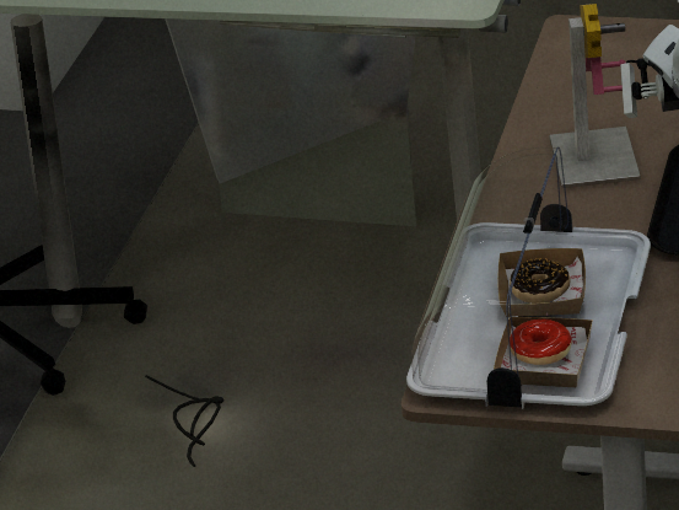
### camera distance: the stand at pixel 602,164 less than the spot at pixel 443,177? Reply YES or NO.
YES

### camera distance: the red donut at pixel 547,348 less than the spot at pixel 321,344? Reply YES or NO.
YES

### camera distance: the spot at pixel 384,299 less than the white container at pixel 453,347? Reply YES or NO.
NO

